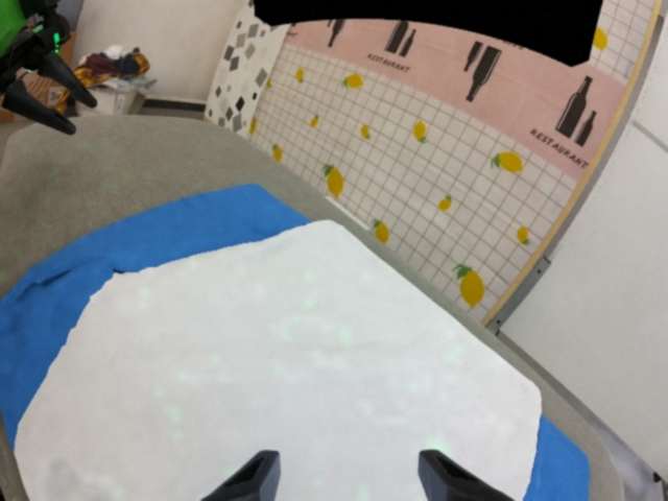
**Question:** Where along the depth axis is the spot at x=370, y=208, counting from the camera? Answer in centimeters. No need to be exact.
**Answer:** ~102 centimeters

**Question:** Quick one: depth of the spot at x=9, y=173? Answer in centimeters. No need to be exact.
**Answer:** ~25 centimeters

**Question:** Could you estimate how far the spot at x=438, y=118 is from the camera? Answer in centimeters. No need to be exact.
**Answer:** ~82 centimeters

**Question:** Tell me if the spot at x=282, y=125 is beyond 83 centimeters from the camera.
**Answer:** yep

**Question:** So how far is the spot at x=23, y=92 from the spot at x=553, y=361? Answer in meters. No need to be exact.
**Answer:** ~1.28 meters

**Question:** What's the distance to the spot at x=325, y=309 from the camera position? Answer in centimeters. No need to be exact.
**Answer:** ~26 centimeters

